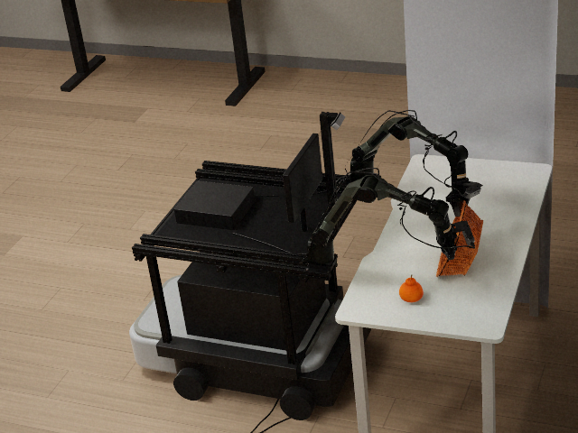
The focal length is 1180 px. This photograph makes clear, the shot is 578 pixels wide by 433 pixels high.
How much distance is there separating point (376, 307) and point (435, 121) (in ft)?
3.678

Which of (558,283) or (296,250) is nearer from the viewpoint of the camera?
(296,250)

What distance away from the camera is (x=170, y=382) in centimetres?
516.9

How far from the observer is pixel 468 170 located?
16.327 feet

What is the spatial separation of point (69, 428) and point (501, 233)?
77.93 inches

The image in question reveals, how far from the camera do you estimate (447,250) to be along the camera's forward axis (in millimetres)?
4178

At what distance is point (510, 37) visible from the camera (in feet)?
15.429

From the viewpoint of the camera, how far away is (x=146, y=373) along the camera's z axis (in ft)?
17.167

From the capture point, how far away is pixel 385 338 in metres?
5.273

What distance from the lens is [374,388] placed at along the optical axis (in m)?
4.997

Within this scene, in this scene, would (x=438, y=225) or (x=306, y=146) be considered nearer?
(x=438, y=225)

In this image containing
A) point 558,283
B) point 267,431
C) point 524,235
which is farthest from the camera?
point 558,283

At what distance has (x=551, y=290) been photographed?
5452mm

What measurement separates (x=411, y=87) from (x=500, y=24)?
0.486 metres

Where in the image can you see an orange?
(405, 293)

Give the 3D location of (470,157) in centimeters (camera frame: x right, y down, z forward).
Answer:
(77.8, -25.4, 506.4)

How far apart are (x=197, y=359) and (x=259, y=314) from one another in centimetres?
35.6

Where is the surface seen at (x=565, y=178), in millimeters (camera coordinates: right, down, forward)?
(1471, -204, 6267)
